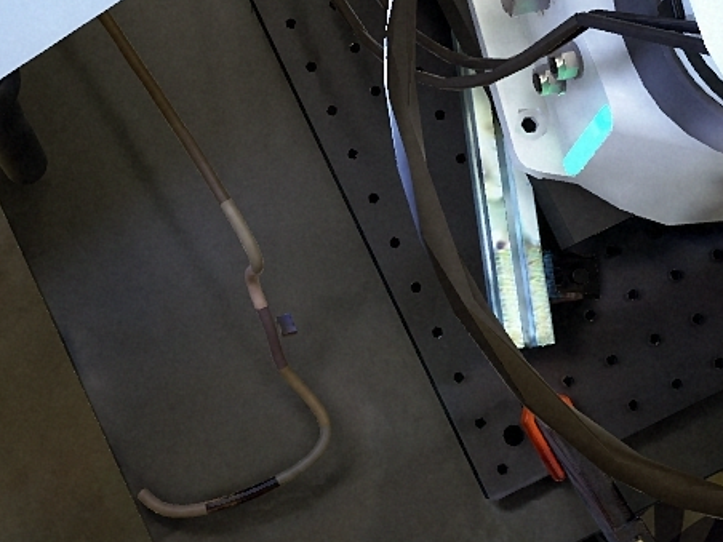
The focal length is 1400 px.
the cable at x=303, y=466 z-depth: 0.685 metres
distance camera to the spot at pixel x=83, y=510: 1.447 metres
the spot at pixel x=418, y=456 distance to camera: 0.721 metres
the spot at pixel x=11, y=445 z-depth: 1.445 metres
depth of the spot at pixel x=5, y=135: 0.577 metres
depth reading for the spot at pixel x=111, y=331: 0.709 metres
